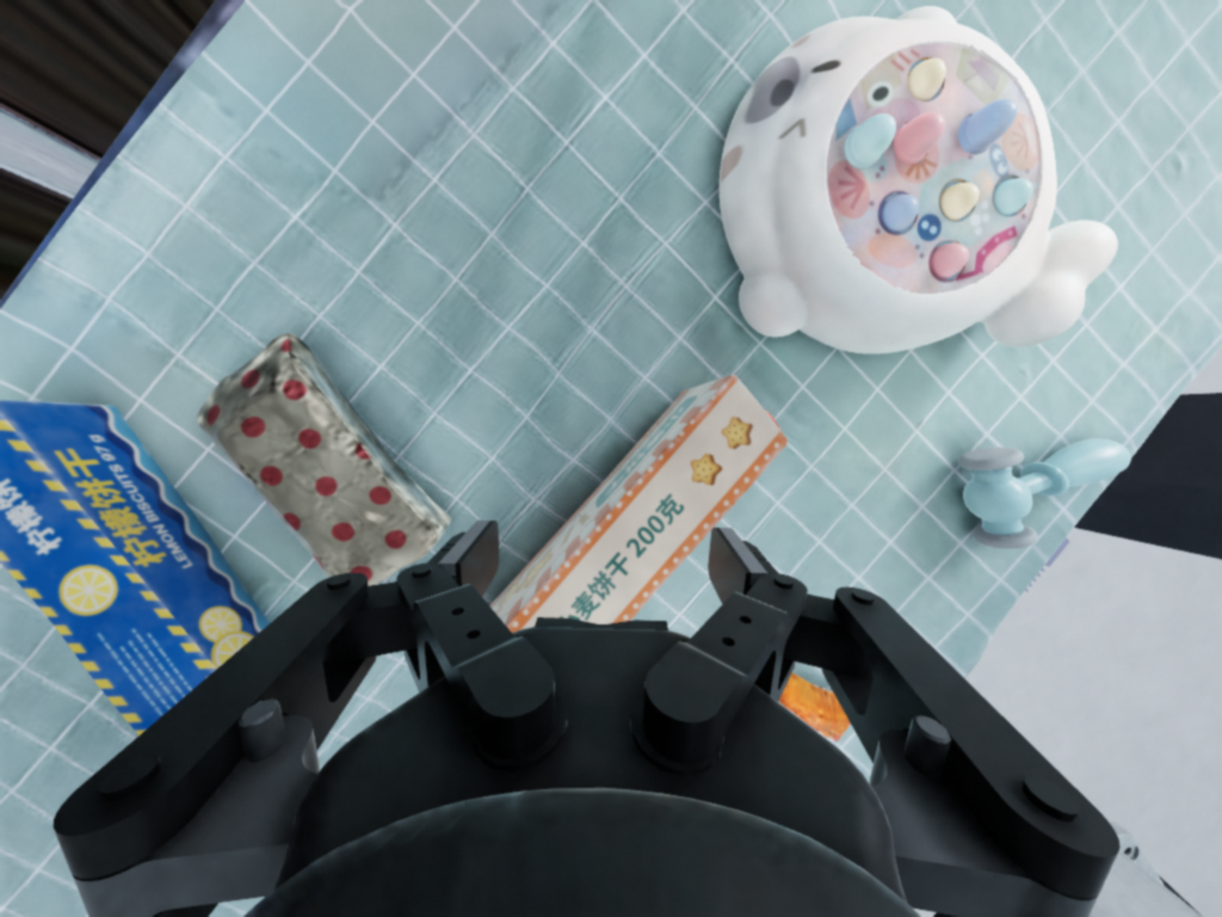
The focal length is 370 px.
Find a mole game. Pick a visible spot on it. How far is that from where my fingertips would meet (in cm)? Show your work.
Where the fingertips would meet: at (604, 542), depth: about 15.4 cm
Mole game: at (839, 219), depth: about 22.1 cm
Ahead = object depth - fingertip depth = 22.1 - 15.4 = 6.7 cm
Right of the fingertips: about 13.9 cm
Down from the fingertips: about -17.7 cm
Straight-line distance = sqrt(ahead^2 + right^2 + down^2) = sqrt(6.7^2 + 13.9^2 + (-17.7)^2) = 23.5 cm
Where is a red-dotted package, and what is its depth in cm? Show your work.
Location: (289, 394)
Opposite edges: (238, 367), (404, 567)
Size in pixels = sqrt((404 - 238)^2 + (567 - 367)^2) = 260 px
Physical size: about 14.8 cm
Depth = focal length * physical size / size in pixels = 370 * 14.8 / 260 = 21.1 cm
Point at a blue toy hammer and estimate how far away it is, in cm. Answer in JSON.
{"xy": [1005, 505], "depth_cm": 26.6}
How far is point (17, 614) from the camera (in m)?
0.243
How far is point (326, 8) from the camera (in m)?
0.224
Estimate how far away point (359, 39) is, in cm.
22.7
